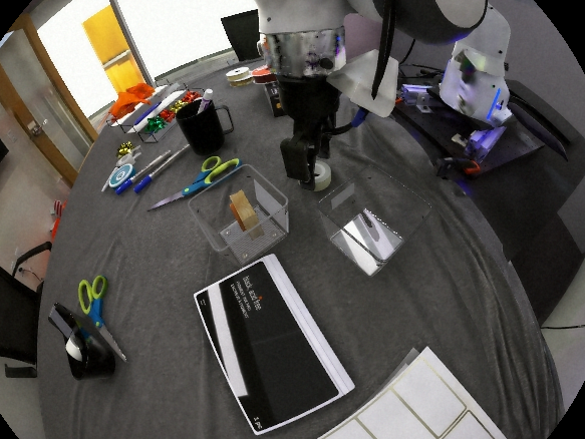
Let me know the depth of the black mug seen at (199, 138). No need to be exact. Tell me briefly.
Answer:
42 centimeters.
Where along the depth axis is the black tape dispenser seen at (97, 363), counting from the camera? No need to be exact. Tell me briefly.
Answer:
19 centimeters, roughly.
Give the range difference of the clear box seen at (382, 242) relative to point (419, 17). No need to be exact. Tell me briefly.
Answer:
20 centimeters, approximately.
Could you check which is nearer to the camera, point (515, 109) or point (532, 283)? Answer in a sentence.
Answer:
Point (515, 109) is in front.
Pick the farther one: point (148, 389) or point (239, 140). Answer in a sentence.
Answer:
I'd go with point (239, 140).
Say the depth of point (275, 402). No need to be exact. Answer in a sentence.
Answer:
I'd say 19 centimeters.
what is distance between the black mug seen at (199, 138) and the black tape dispenser seen at (97, 363)
No need to be exact. Tell me briefly.
Answer:
Somewhere around 43 centimeters.
